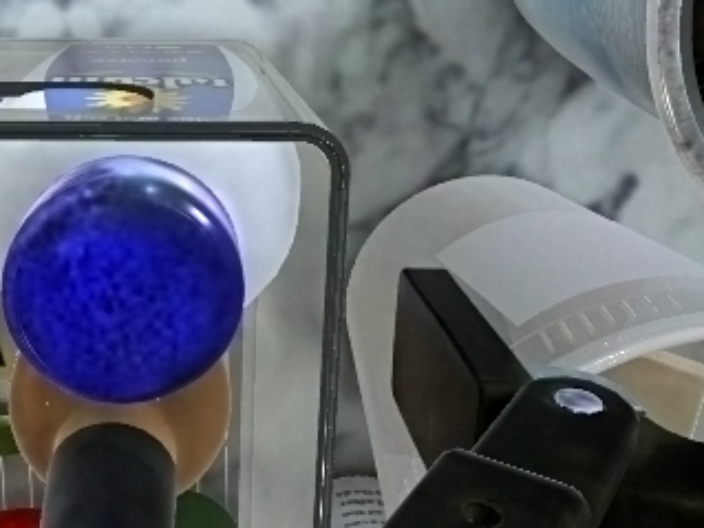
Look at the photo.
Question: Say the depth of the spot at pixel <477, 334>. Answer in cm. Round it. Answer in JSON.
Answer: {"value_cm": 12}

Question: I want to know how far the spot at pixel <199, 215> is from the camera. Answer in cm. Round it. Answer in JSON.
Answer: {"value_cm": 14}

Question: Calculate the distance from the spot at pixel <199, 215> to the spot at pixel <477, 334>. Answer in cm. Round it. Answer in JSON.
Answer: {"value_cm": 5}

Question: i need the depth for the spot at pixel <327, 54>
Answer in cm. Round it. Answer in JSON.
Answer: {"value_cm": 28}

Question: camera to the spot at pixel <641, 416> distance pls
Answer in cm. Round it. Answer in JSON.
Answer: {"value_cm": 11}

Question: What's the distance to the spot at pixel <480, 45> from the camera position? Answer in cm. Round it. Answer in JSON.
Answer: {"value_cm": 29}

